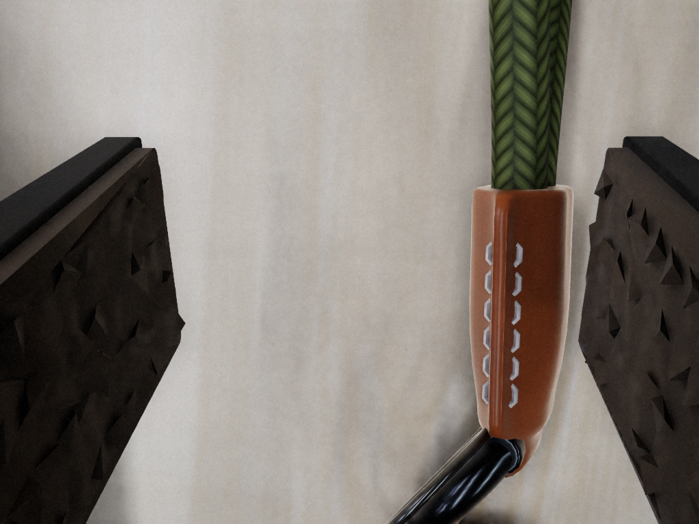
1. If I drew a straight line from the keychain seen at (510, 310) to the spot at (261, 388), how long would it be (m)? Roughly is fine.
around 0.05 meters
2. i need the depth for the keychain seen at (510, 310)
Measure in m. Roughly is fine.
around 0.09 meters
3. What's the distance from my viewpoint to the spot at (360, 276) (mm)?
around 116 millimeters
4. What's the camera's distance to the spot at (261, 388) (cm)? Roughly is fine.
around 12 centimeters
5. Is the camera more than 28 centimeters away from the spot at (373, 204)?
no
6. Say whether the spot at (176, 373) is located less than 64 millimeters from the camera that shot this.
no
